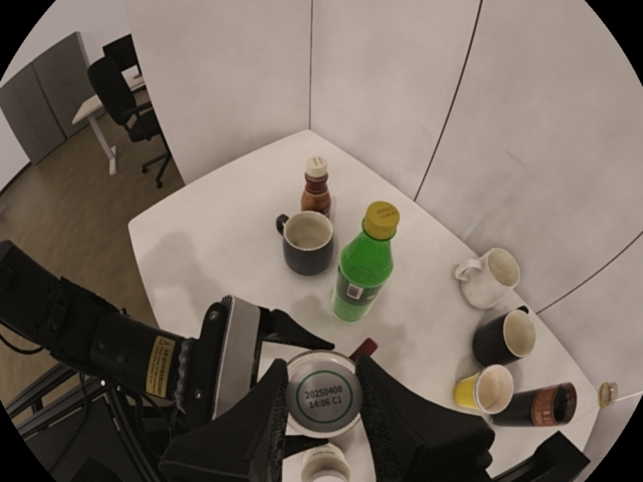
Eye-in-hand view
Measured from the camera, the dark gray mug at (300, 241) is 47.2 centimeters away.
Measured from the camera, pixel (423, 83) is 36.6 centimeters away.
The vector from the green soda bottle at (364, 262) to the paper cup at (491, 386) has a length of 31.6 centimeters.
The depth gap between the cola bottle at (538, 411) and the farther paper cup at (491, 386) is 10.3 centimeters.
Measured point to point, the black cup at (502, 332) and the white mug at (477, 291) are 10.2 centimeters apart.
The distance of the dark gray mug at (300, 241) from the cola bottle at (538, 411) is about 49.6 centimeters.
